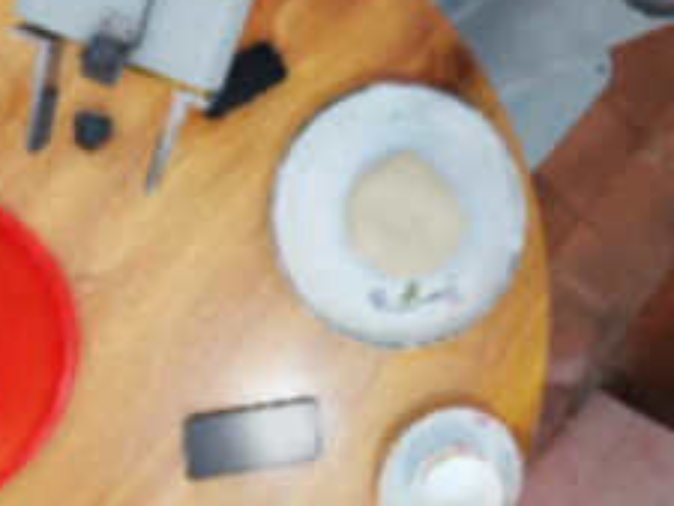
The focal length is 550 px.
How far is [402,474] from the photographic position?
0.76 m

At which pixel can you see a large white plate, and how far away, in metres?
[310, 184], 0.695 metres

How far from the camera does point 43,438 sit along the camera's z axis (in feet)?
2.22

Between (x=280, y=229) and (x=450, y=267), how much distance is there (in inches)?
9.27

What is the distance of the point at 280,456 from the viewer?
724 millimetres

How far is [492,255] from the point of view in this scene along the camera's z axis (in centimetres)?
74.4

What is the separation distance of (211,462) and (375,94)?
500 millimetres

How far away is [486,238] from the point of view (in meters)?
0.74

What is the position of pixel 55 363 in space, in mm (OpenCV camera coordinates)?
(-314, 120, 659)

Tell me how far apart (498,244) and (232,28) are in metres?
0.47

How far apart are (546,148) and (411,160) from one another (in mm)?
567

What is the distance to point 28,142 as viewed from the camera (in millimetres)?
454

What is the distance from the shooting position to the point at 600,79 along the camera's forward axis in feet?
3.69

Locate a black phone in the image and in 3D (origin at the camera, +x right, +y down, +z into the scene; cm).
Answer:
(202,450), at (-15.8, 23.6, 70.7)

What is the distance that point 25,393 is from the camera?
612mm

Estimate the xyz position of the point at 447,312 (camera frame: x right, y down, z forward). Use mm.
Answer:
(155, 74, 740)
